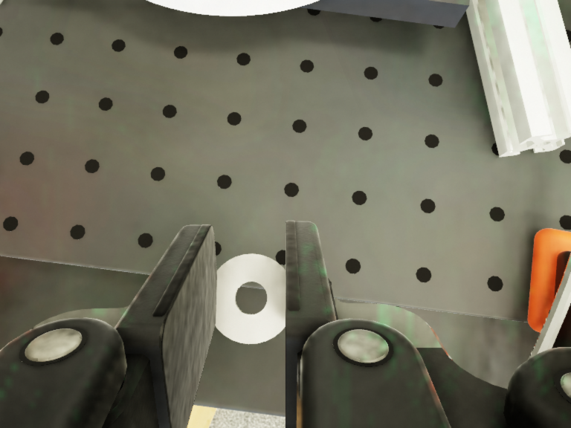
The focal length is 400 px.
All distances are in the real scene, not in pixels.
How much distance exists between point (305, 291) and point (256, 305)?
3.95 inches

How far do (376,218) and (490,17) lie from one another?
8.3 centimetres

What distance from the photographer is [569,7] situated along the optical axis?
0.160 meters

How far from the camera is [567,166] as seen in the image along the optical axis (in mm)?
148

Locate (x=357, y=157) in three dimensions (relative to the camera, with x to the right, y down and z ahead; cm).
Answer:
(2.7, -2.1, 14.9)

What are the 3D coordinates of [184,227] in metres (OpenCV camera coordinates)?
(-0.020, 0.003, 0.078)

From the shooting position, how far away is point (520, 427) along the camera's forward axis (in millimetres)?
33

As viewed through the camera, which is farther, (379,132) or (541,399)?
(379,132)

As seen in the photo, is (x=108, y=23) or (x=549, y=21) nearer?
(x=549, y=21)

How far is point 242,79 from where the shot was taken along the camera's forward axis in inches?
6.12

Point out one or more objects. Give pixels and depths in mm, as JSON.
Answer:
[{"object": "washer", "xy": [242, 322], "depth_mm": 84}]

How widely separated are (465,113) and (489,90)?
1.1cm

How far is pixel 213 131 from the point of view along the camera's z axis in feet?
0.498

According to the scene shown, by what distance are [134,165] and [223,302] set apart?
0.283ft

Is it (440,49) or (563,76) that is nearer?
(563,76)

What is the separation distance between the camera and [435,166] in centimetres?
14.8

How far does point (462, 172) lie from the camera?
0.148 meters

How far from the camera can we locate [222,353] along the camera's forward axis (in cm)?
14.7
